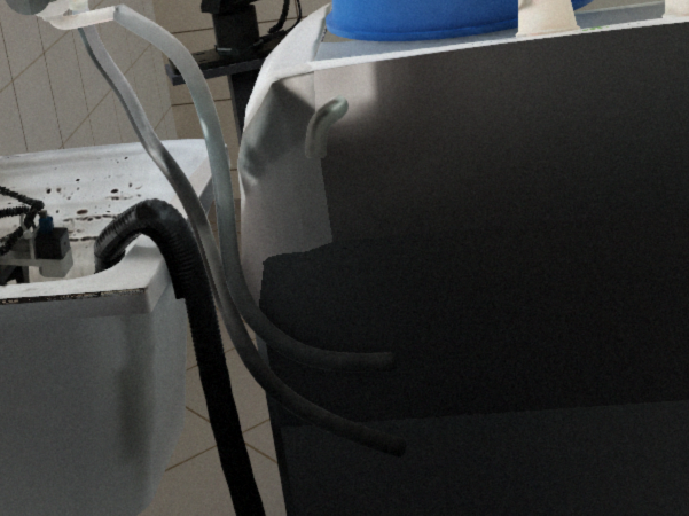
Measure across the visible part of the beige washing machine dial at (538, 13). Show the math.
Physical span ≈ 4.7 cm
Edge pixels: (518, 16), (573, 9)
Span in pixels = √((573 - 518)² + (16 - 9)²) = 55 px
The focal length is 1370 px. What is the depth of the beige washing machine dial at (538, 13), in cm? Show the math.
Distance from the camera = focal length × physical span / span in pixels = 1370 × 4.7 / 55 = 117.1 cm
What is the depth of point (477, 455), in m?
1.253
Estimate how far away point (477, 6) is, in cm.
136.4
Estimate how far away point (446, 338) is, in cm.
122.7
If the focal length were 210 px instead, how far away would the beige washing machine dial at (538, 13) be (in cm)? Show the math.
Distance from the camera = focal length × physical span / span in pixels = 210 × 4.7 / 55 = 17.9 cm
